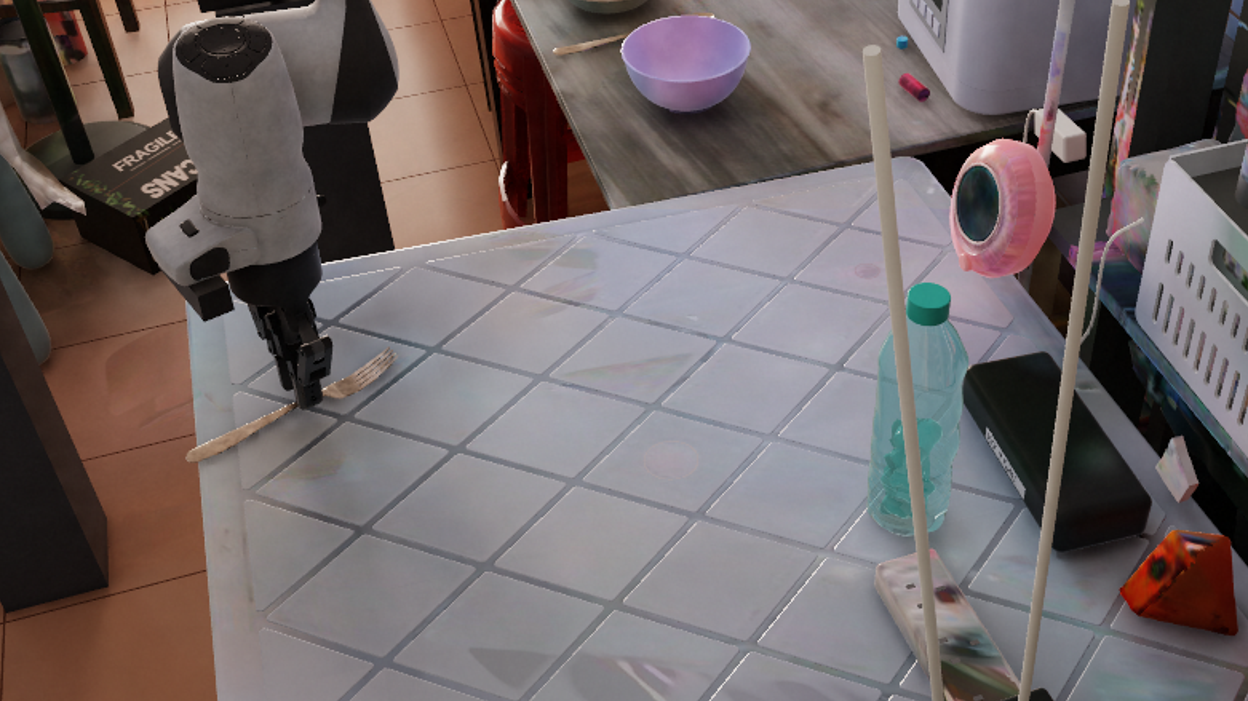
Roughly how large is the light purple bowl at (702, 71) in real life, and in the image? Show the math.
Real size ≈ 13.7 cm
Edges: (625, 64), (746, 64)
Size in pixels = 746 - 625 = 121 px
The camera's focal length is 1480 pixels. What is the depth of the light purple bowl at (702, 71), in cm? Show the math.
Distance from the camera = focal length · real size / size in pixels = 1480 · 13.7 / 121 = 167.6 cm
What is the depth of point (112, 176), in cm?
271.8
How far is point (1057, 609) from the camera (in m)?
1.148
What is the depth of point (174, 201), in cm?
268.7
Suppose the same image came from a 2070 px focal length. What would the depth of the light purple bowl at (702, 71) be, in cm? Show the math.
Distance from the camera = focal length · real size / size in pixels = 2070 · 13.7 / 121 = 234.4 cm
